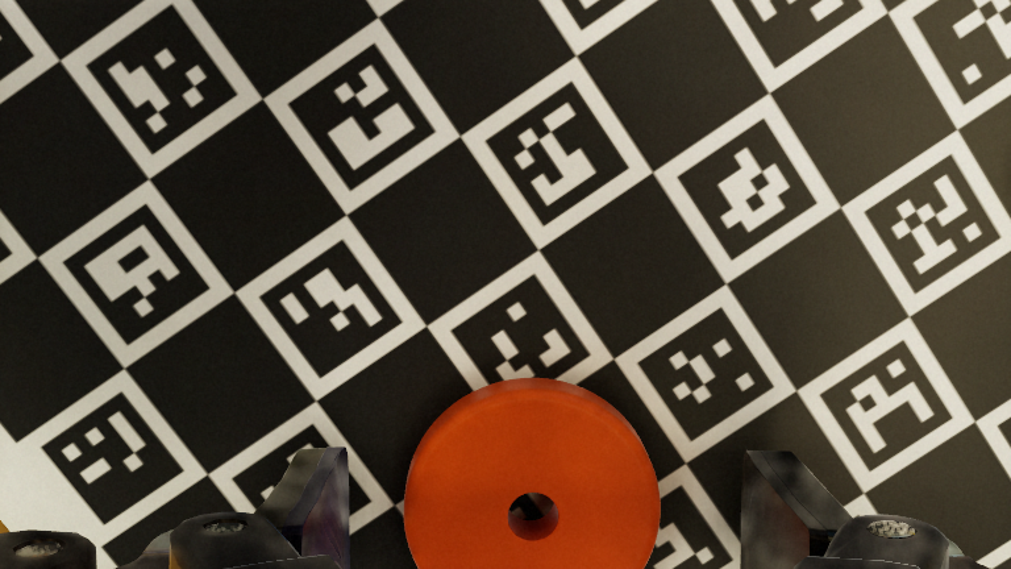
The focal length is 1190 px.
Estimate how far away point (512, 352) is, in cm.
17.6
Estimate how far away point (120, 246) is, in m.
0.171
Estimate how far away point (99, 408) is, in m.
0.176
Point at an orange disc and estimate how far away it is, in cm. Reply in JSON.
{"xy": [471, 477], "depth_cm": 17.2}
